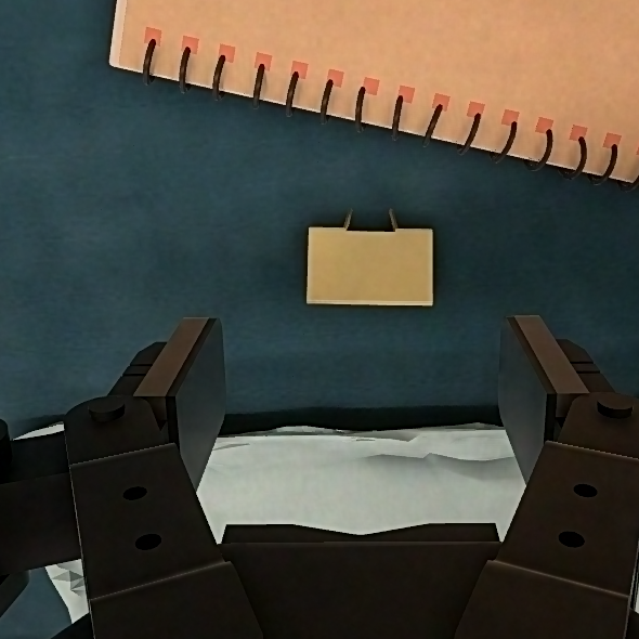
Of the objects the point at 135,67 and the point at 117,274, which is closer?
the point at 135,67

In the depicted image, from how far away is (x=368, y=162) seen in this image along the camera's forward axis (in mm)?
194

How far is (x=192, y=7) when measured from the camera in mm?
172

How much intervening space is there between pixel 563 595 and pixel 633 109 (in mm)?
143

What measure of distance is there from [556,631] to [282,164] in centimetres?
15.1

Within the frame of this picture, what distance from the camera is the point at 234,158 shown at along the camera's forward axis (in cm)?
19.5

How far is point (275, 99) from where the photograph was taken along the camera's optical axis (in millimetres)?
179

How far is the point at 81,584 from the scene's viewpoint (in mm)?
237

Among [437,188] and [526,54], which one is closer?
[526,54]

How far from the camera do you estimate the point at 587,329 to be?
21.1 centimetres

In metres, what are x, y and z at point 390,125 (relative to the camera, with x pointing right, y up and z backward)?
(0.017, 0.046, -0.181)

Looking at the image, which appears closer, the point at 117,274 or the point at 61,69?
the point at 61,69

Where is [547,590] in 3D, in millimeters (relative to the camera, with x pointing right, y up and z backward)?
(19, -23, -65)

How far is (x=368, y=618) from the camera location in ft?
0.247

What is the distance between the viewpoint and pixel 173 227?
0.669 ft

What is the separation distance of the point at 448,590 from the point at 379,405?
0.477ft

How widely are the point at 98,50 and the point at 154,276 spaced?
0.059 m
